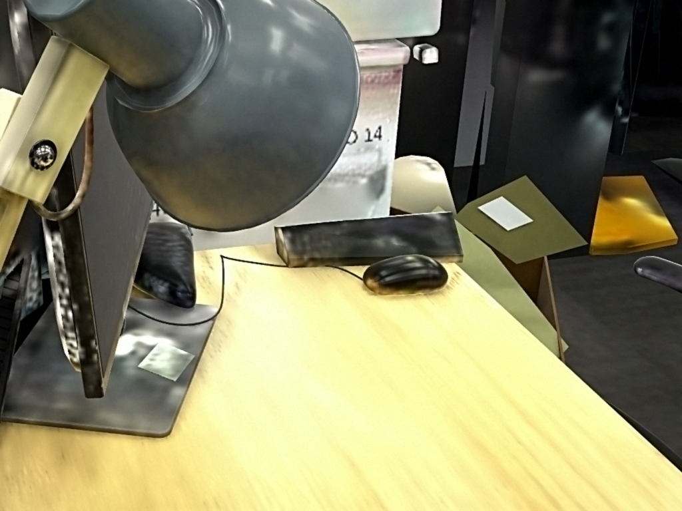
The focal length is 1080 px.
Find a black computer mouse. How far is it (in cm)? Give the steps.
Location: (418, 280)
Endpoints: (362, 277), (447, 272)
Size in pixels = √((447 − 362)² + (277 − 272)²) = 85 px
Actual size ≈ 10.7 cm
Depth = focal length × actual size / size in pixels = 1080 × 10.7 / 85 = 136.0 cm
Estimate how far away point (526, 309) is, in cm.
198.1
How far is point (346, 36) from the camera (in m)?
0.62
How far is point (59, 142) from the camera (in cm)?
53.4
